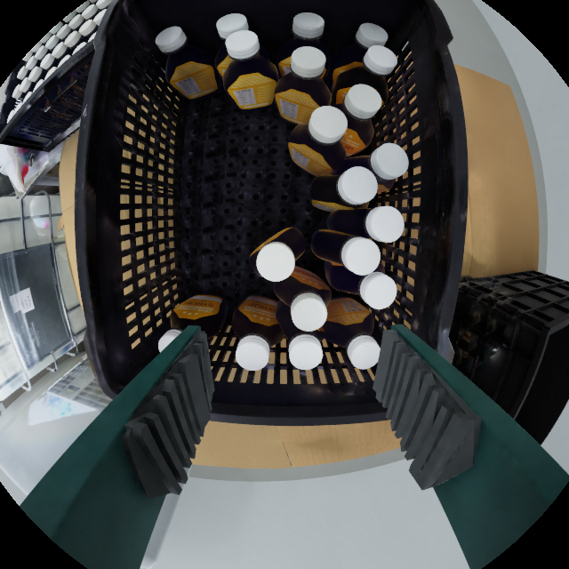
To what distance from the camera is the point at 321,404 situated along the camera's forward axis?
21.7cm

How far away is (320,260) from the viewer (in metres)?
0.393

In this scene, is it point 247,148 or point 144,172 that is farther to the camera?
point 247,148

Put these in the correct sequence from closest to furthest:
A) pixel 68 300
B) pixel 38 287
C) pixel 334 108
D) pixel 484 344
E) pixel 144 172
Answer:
pixel 334 108, pixel 144 172, pixel 484 344, pixel 38 287, pixel 68 300

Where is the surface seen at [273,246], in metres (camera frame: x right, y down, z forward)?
(-0.010, -0.035, 0.219)

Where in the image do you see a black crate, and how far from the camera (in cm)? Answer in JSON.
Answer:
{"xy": [73, 128], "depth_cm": 33.1}

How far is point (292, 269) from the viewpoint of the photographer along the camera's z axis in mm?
224

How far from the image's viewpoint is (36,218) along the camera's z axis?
0.689m

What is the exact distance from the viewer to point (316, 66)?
17.1 centimetres

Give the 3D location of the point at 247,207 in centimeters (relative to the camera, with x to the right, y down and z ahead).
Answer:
(-6.0, -12.4, 36.8)

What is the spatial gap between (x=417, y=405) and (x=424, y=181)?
0.223m

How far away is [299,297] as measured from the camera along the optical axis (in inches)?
9.57

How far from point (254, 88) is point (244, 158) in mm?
120

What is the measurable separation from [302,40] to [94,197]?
0.964 ft

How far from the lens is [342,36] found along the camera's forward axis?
189 mm

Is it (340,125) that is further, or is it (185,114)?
(185,114)

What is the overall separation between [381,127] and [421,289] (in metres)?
0.261

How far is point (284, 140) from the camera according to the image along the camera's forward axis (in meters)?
0.341

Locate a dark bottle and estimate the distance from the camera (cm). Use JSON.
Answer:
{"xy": [261, 77], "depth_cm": 22.7}
